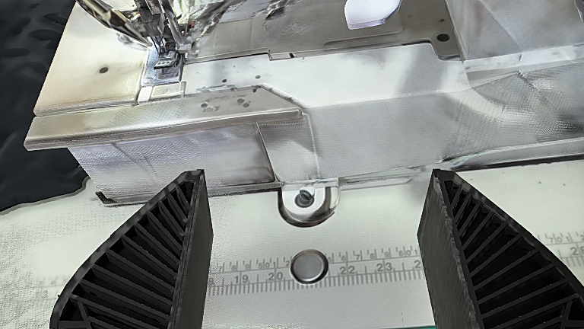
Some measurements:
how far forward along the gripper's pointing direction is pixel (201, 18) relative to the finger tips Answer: around 0.265 m
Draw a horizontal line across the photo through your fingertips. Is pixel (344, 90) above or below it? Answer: above
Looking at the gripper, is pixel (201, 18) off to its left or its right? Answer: left
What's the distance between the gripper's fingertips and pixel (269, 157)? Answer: around 0.238 m
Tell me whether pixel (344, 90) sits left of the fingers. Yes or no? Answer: no
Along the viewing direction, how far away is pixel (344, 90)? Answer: around 0.335 m
